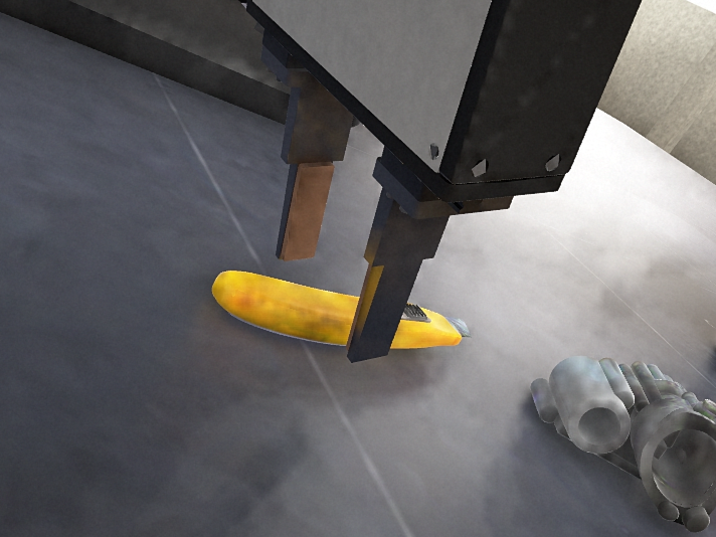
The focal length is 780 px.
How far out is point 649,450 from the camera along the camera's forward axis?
1.107 ft

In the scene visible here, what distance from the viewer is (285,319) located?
299mm

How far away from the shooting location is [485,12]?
186 millimetres

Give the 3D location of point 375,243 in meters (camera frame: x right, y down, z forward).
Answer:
(0.006, -0.008, 0.258)

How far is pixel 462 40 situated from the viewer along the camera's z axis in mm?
195

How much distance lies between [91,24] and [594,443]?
37.3 cm

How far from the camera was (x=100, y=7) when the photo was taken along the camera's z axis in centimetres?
48.5

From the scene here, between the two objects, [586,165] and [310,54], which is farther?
[586,165]

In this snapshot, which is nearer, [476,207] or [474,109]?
[474,109]

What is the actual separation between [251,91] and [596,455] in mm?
333

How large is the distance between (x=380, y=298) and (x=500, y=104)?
0.098m

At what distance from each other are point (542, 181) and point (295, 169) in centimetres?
11.9

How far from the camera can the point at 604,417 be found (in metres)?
0.368

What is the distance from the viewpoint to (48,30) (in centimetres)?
46.7

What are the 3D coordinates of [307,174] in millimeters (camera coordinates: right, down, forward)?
(-20, -37, 311)

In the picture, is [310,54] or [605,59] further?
[310,54]

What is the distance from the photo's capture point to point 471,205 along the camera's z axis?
0.217 m
